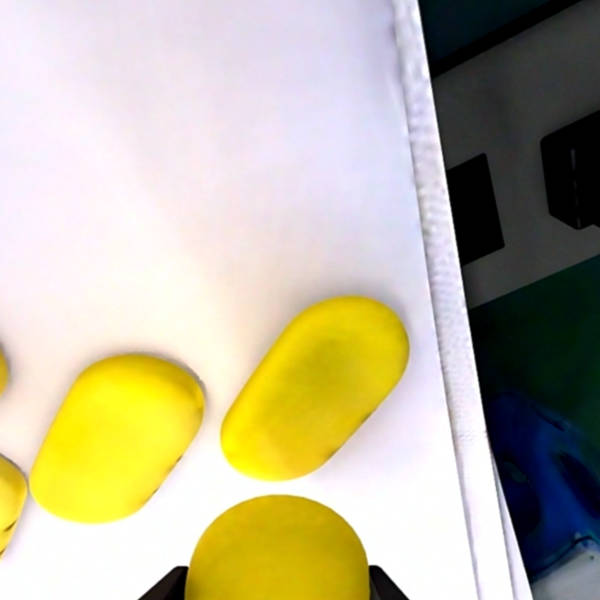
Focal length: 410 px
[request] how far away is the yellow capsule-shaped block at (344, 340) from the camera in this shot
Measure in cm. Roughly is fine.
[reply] about 12 cm
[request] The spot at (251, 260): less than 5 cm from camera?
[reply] no
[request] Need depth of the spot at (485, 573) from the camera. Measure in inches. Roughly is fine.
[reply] about 10 in
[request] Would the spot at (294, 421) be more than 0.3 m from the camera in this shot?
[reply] no
